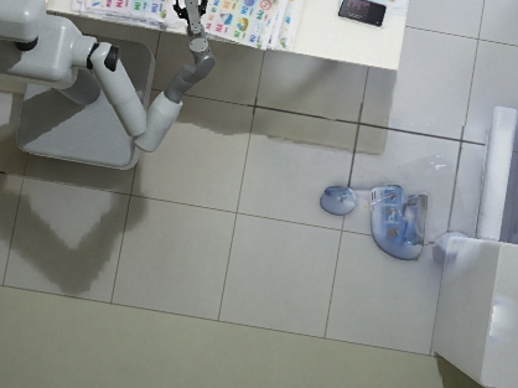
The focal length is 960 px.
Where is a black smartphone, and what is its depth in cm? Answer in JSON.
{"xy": [369, 9], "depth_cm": 329.4}
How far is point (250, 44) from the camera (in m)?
3.268
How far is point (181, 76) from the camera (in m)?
2.903
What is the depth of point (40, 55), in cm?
279.7
